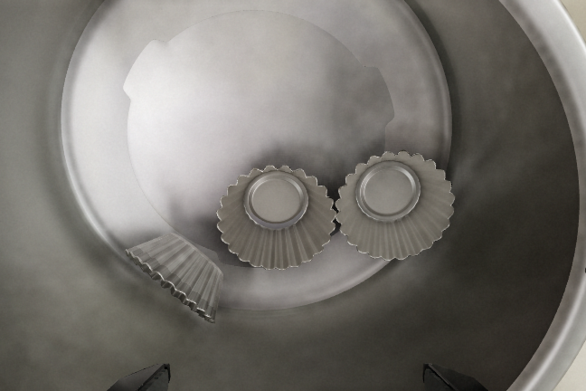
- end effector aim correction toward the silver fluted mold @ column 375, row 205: 39 millimetres right and 1 millimetre up
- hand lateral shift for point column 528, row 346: 75 millimetres right
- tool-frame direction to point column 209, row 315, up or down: Down
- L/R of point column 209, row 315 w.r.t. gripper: Left
